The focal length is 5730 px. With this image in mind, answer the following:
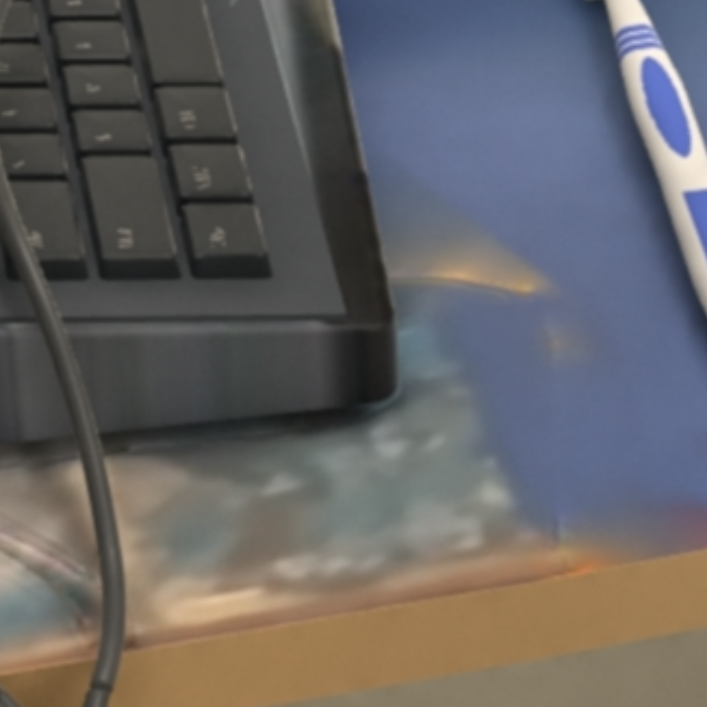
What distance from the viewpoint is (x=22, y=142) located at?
115.3 centimetres

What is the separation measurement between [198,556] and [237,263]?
0.220 ft

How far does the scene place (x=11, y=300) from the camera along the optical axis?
1111 mm

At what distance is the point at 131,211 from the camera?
1.13 m

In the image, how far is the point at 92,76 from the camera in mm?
1177

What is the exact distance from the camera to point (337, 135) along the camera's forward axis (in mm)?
1174

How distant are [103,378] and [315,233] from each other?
2.24 inches

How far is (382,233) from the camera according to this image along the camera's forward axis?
3.859ft

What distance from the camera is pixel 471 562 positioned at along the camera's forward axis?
1078mm

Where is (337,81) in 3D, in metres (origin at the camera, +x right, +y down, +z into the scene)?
(-0.003, -0.057, 1.192)

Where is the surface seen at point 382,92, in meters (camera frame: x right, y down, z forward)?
(0.006, -0.056, 1.223)

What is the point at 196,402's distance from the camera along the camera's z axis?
111.7 cm

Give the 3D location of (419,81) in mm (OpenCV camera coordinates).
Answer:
(14, -58, 1226)

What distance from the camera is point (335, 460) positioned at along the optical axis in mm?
1109
